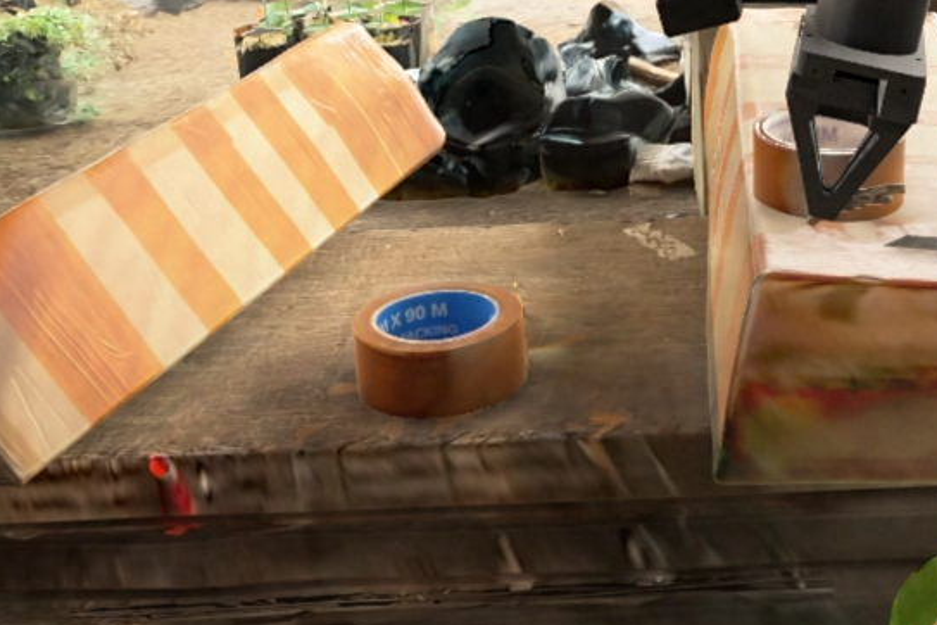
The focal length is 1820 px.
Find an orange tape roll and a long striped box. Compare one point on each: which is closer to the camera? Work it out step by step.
Orange tape roll: pixel (470, 349), depth ≈ 108.8 cm
Long striped box: pixel (275, 187), depth ≈ 132.1 cm
Comparison: 108.8 < 132.1
Answer: orange tape roll
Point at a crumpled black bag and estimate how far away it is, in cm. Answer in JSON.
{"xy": [504, 116], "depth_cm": 234.5}
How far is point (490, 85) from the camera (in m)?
2.378
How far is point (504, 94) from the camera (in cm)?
237.6
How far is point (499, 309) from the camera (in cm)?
114.2
